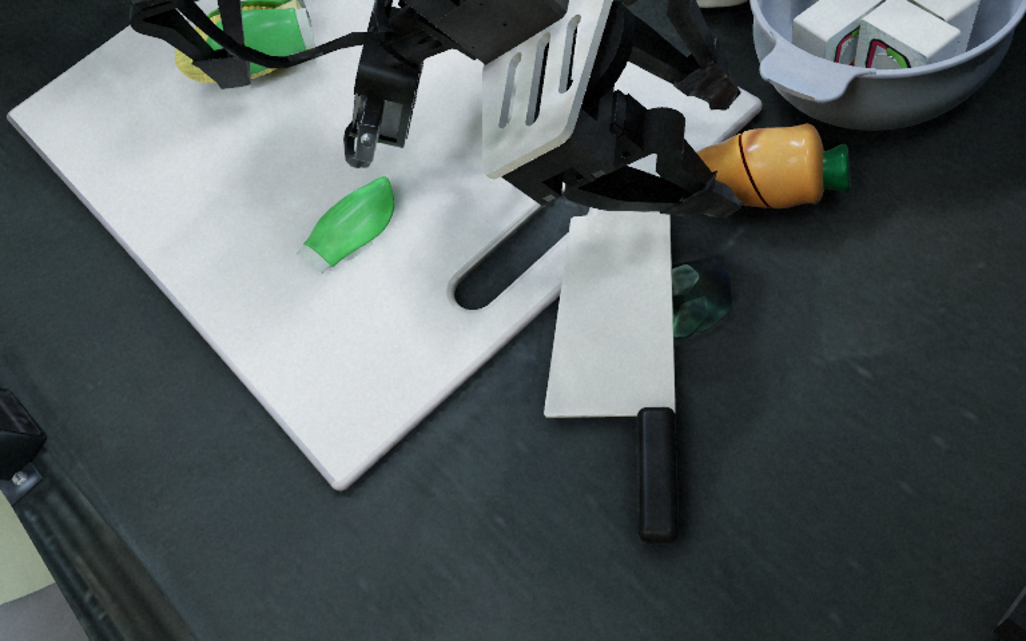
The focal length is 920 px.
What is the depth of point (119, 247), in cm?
50.4
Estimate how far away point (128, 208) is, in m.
0.51
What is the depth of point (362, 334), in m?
0.43
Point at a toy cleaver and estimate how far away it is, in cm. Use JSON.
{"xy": [607, 253], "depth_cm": 42.7}
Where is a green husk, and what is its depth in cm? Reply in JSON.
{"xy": [365, 218], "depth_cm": 45.9}
